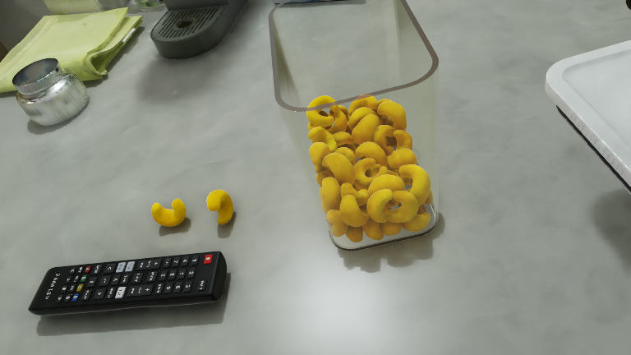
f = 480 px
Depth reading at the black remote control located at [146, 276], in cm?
39.1 cm.
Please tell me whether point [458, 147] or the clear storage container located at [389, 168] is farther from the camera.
Point [458, 147].
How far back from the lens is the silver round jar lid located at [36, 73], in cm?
61.5 cm.
